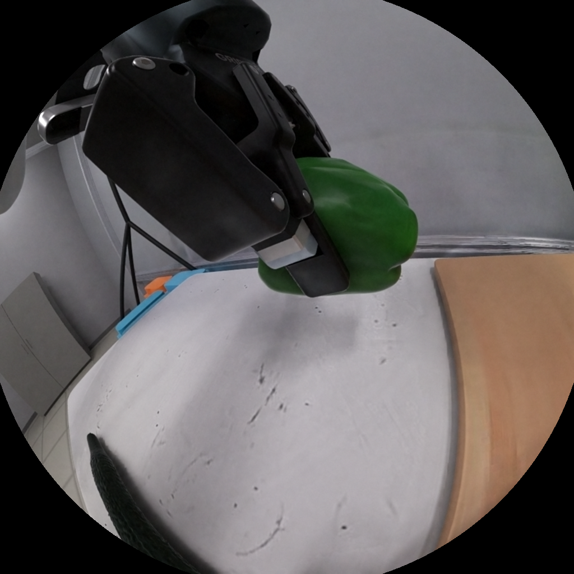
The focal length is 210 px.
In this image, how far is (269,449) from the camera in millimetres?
144

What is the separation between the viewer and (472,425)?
0.266 ft

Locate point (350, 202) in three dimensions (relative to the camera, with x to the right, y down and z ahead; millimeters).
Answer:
(24, -32, 72)

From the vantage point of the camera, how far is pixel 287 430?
15.8 cm

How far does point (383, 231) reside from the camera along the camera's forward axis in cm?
7.4

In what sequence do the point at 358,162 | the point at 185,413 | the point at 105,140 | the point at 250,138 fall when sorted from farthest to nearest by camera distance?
the point at 358,162, the point at 185,413, the point at 250,138, the point at 105,140

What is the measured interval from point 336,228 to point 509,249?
565 mm

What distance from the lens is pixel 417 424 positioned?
119 mm

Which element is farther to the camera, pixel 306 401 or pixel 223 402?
pixel 223 402

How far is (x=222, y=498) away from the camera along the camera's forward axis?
106 millimetres

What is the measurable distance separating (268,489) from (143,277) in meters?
1.593

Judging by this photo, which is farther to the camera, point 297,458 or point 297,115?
point 297,458

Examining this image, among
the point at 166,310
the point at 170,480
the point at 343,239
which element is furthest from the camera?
the point at 166,310

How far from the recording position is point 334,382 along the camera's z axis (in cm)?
18.7

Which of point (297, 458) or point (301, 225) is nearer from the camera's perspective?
point (301, 225)

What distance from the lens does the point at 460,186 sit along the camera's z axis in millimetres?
334

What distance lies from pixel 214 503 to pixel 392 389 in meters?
0.192

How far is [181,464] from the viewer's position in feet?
0.460

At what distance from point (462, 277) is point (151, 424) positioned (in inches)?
17.79

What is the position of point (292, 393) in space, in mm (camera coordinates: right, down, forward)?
(5, 108, 191)

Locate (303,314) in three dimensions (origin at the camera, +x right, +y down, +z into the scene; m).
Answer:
(0.024, 0.040, 0.295)

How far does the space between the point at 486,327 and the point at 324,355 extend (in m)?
0.180

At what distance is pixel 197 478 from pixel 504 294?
38.4 cm
